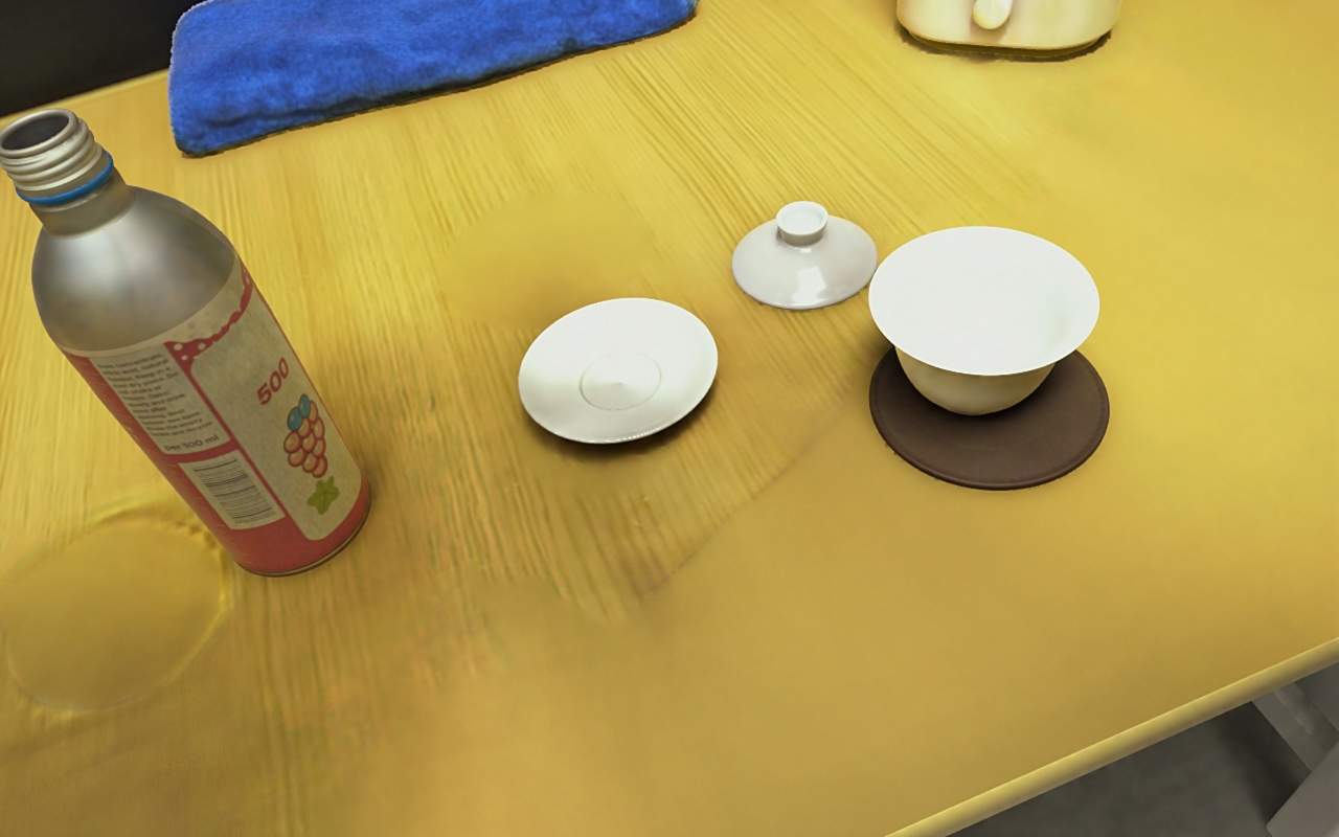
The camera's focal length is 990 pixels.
Prompt: Camera-to-white teacup at column 1003, row 317 range?
Response: Roughly 17.0in

Prompt: Tell me the width of the white teacup at column 1003, row 317 in the real world.
Response: Roughly 3.2in

